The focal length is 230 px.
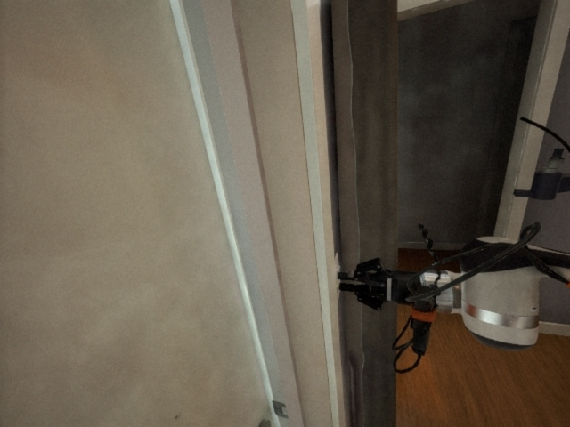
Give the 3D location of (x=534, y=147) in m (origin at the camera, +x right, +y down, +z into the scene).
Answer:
(1.346, -0.358, 1.228)

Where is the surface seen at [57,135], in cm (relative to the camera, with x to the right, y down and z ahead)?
(-16.7, -5.7, 16.7)

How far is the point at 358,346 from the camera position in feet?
2.485

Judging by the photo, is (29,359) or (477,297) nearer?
(29,359)

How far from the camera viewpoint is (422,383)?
1.388 m

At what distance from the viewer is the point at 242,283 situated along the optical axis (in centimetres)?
66.7

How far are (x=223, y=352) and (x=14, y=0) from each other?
42.7cm

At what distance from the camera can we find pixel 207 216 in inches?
13.14

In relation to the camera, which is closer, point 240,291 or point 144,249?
point 144,249

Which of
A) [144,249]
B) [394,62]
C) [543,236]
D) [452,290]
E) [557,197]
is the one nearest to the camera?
[144,249]

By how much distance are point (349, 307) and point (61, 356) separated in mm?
725

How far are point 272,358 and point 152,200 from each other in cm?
40.6

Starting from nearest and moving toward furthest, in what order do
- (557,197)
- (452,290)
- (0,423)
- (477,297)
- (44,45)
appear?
(0,423) → (44,45) → (477,297) → (452,290) → (557,197)

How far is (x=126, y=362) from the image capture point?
0.212 m

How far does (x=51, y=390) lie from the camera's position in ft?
0.526

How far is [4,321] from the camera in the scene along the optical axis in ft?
0.460

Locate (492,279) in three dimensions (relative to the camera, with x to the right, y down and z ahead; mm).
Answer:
(328, 105, 361)

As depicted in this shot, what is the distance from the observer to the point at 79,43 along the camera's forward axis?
0.597ft

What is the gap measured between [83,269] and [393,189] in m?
0.674

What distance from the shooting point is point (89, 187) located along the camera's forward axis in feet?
0.611

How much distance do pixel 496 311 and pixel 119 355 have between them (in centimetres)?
50.6

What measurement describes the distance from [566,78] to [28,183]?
1928 millimetres

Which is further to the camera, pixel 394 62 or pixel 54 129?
pixel 394 62
